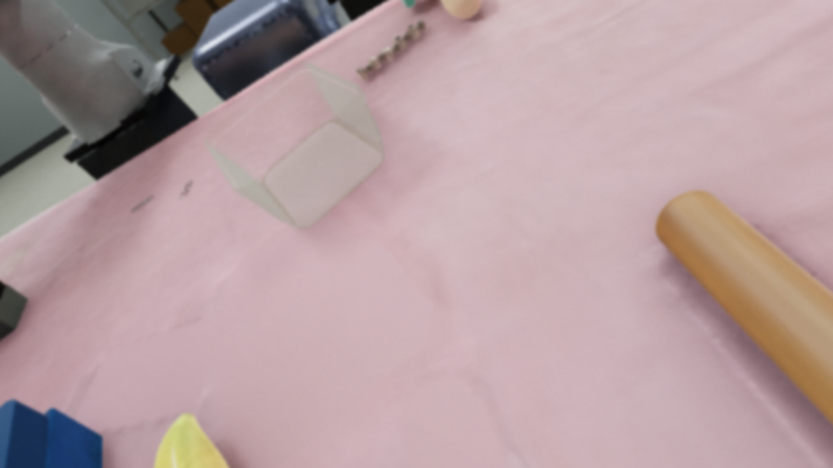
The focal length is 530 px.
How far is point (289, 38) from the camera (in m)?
0.827
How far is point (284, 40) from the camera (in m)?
0.828
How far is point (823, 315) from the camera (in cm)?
15.5
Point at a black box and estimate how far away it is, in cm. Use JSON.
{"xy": [4, 308], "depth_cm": 50.6}
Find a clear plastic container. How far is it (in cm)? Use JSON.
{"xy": [286, 131], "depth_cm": 46.8}
